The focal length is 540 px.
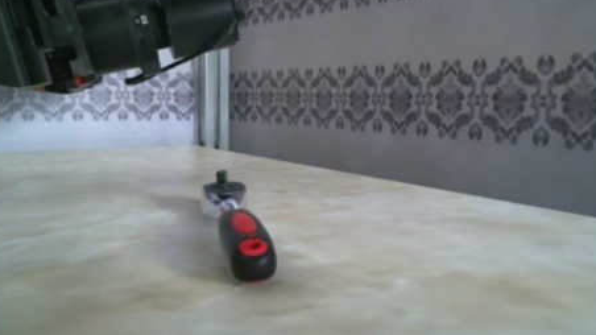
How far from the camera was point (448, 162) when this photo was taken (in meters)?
0.499

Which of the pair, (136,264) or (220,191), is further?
(220,191)

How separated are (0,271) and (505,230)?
0.245 m

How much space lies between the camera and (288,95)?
692mm

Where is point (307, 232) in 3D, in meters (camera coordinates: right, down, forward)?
(0.005, 0.034, 0.282)

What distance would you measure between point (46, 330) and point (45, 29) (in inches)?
9.24

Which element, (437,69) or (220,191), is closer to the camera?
(220,191)

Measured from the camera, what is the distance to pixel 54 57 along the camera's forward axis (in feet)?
1.360

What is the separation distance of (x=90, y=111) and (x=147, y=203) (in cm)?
42.9

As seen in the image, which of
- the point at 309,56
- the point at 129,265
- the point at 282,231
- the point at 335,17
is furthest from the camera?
the point at 309,56

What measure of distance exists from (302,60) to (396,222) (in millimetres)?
393

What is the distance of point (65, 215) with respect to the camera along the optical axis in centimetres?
31.1

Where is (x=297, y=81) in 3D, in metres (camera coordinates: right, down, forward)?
(-0.001, -0.108, 0.675)

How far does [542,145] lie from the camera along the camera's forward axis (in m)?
0.427

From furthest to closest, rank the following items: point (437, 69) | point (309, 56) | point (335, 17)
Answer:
point (309, 56)
point (335, 17)
point (437, 69)

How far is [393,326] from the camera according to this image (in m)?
0.168

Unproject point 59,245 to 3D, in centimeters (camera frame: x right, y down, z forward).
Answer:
(-10.9, 3.6, 24.9)

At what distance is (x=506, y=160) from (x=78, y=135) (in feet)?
1.766

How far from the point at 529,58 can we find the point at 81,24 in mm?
337

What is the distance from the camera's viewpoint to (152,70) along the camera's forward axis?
15.49 inches

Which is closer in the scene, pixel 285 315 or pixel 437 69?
pixel 285 315

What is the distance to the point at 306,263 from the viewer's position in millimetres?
231

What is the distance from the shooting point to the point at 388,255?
245 millimetres
